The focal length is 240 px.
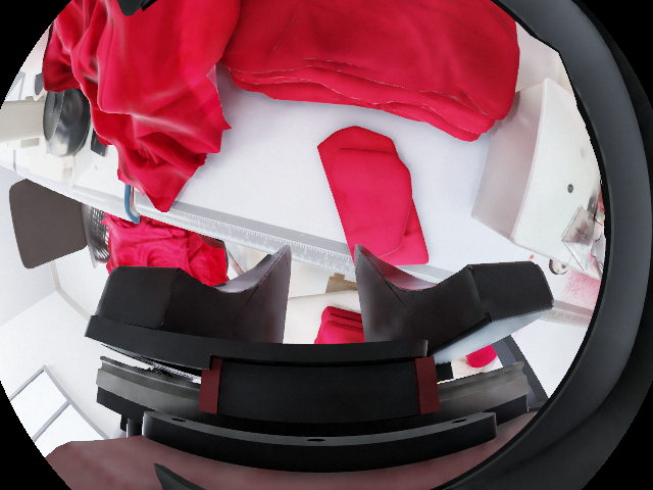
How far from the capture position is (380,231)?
0.819 ft

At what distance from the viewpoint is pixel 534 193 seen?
0.423ft

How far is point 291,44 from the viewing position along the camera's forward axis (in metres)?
0.143

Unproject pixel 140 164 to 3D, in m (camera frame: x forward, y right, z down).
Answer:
(0.227, -0.229, -0.098)

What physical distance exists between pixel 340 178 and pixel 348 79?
100mm

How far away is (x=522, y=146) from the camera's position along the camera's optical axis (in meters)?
0.138

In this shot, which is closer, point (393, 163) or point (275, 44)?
point (275, 44)

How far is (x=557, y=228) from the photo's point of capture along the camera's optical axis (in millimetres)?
131

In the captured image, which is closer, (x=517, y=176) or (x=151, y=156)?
(x=517, y=176)

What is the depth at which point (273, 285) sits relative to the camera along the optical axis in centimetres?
10.4

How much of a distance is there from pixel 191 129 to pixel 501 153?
295mm

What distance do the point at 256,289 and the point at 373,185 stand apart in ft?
0.614

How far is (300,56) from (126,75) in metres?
0.129

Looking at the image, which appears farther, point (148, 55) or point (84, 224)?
point (84, 224)

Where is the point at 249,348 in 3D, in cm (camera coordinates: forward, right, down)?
(2.8, -1.0, 1.3)

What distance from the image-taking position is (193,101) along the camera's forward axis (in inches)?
6.34

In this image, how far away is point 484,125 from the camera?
0.171 m
